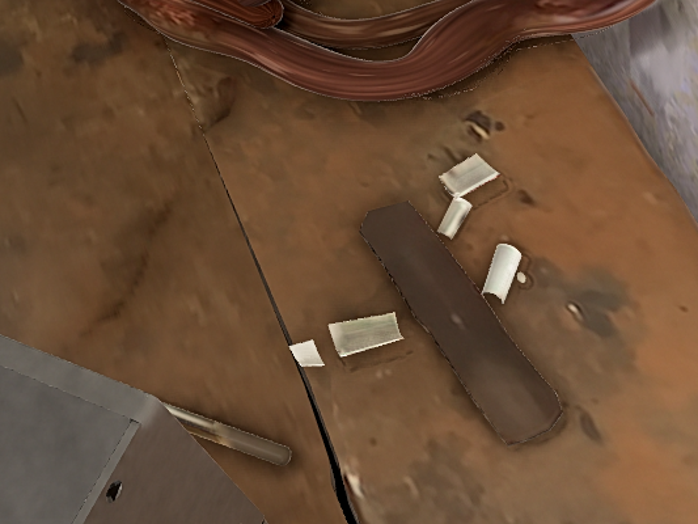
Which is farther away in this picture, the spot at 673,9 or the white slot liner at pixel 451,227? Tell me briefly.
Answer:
The spot at 673,9 is the farther one.
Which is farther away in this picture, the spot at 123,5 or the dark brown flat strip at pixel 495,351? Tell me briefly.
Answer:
The spot at 123,5 is the farther one.
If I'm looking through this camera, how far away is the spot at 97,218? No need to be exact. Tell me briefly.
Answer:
I'd say 18 in.
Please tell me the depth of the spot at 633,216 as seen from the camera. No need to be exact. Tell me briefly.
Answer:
I'd estimate 17 in.
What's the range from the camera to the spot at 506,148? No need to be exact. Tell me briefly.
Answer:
Maybe 18 in.
